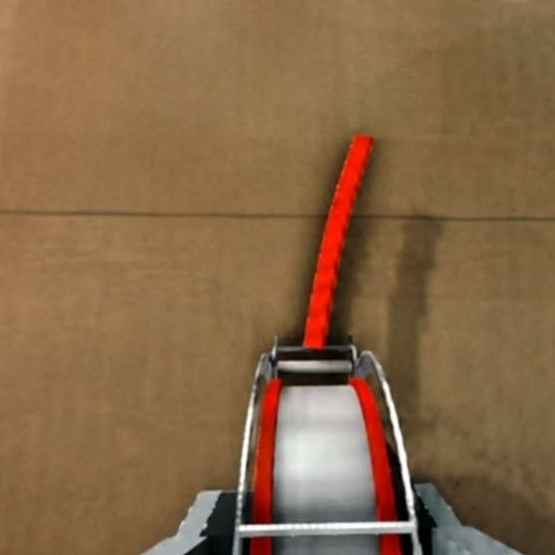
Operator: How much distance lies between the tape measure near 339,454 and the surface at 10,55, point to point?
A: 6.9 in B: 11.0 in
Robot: A
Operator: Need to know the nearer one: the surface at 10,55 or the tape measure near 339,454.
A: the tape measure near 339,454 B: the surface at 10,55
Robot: A
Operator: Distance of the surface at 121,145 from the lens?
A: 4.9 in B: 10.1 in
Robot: A
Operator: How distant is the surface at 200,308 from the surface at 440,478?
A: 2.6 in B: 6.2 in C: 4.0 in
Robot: C
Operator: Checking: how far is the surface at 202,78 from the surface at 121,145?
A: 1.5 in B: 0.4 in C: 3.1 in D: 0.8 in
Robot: A
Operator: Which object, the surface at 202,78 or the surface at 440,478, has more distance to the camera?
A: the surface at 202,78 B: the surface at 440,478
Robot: A
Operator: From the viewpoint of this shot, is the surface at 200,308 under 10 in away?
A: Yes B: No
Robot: A
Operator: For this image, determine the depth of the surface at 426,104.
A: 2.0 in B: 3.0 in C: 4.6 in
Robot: C
